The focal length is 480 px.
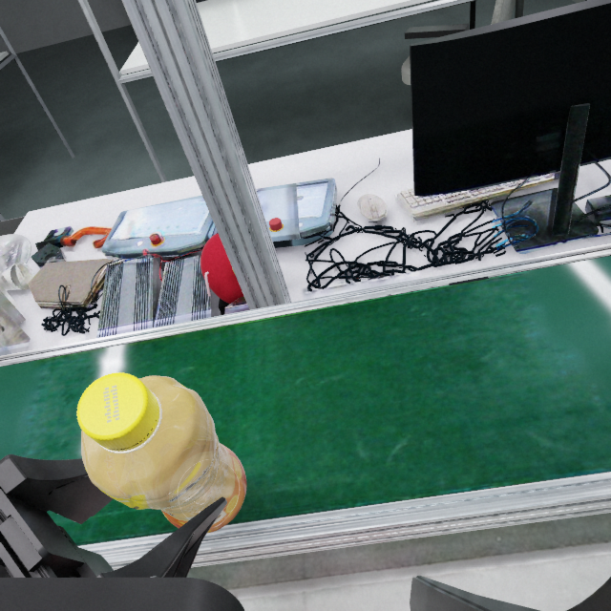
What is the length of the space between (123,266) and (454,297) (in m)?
0.86

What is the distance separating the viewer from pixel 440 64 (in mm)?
820

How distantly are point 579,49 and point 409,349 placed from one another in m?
0.66

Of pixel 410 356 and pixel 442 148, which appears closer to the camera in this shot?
pixel 410 356

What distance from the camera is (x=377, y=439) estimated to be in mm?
467

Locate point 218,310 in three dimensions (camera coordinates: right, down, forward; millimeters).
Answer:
(-193, 12, 1063)

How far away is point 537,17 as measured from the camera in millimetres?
782

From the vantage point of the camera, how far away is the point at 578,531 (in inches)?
21.92

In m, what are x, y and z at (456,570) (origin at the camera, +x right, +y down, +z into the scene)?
(0.174, 0.304, 0.553)

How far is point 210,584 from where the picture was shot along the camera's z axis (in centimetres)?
3.8

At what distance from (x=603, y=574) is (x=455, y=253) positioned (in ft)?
2.19

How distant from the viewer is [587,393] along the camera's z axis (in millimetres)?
457

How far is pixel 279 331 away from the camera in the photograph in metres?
0.59

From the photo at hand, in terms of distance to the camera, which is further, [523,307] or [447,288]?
[447,288]

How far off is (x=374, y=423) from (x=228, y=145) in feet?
1.14

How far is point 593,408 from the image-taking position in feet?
1.46

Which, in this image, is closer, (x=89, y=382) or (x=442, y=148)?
(x=89, y=382)
